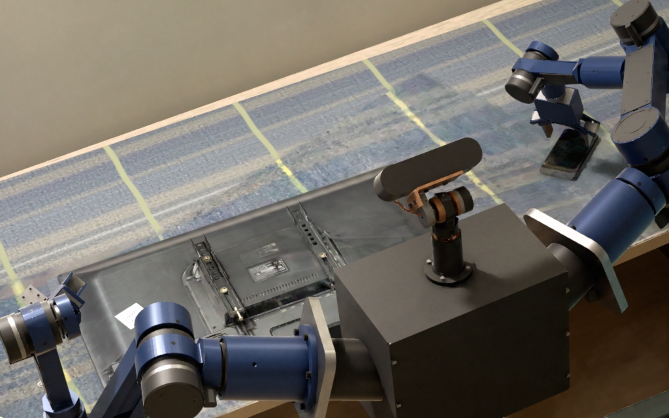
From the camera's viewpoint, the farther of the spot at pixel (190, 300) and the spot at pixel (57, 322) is the spot at pixel (190, 300).
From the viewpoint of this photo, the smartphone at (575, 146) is 3.40m away.
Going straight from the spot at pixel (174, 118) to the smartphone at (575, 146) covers 0.90m.
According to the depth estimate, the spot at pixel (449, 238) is 2.28m from the camera.
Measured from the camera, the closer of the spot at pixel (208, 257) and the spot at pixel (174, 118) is the spot at pixel (208, 257).
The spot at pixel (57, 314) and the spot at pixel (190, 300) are 0.90m apart.
